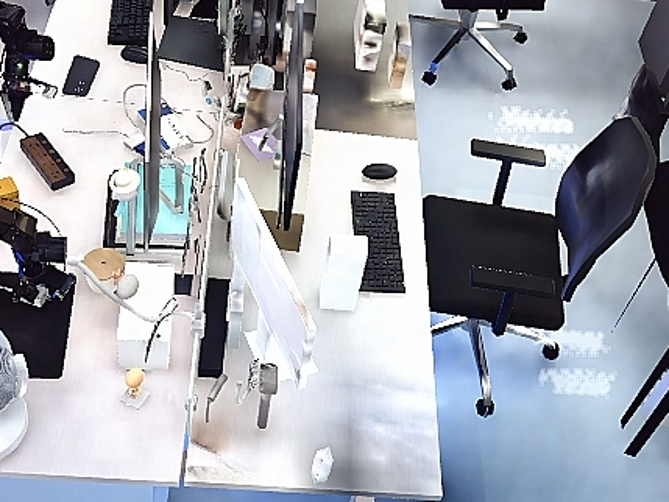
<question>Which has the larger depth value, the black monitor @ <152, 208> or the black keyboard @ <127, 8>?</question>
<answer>the black keyboard</answer>
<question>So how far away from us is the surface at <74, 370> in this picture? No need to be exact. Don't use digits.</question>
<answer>two hundred thirty-two centimetres</answer>
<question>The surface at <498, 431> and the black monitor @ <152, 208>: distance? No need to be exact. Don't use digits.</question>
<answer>one hundred fifty-three centimetres</answer>
